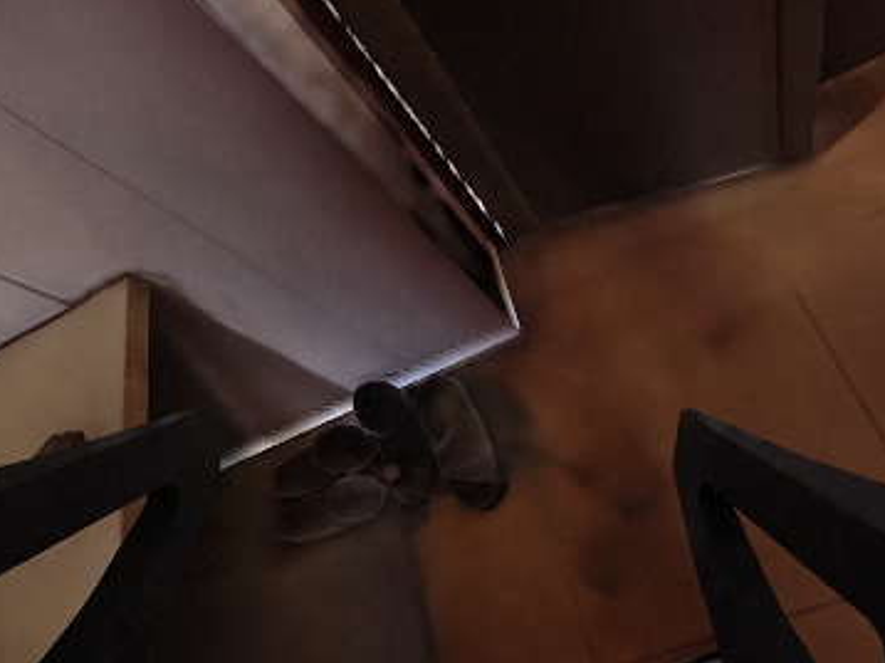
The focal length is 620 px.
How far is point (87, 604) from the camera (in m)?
0.10
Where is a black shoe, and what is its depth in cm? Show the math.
Location: (386, 419)
Edge pixels: (369, 381), (427, 494)
Size in pixels = √((427 − 369)² + (494 − 381)²) = 127 px
Physical size ≈ 22.6 cm
Distance from the camera = focal length × physical size ÷ size in pixels = 620 × 22.6 ÷ 127 = 110.3 cm
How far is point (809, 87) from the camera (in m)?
0.93
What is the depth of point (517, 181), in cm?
110.1
